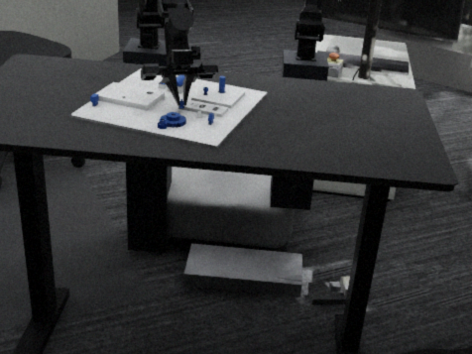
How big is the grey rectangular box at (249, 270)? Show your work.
True size ≈ 39.8 cm
Edges: (186, 264), (302, 275)
Size in the image = √((302 - 186)² + (275 - 264)²) = 117 px
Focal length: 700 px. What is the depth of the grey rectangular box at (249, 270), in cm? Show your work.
Depth = focal length · true size / size in the image = 700 · 39.8 / 117 = 238.1 cm
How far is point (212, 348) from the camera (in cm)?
211.7
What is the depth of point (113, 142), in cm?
159.2
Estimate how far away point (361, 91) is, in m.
1.989
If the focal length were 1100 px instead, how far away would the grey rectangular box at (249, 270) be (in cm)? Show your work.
Depth = focal length · true size / size in the image = 1100 · 39.8 / 117 = 374.2 cm
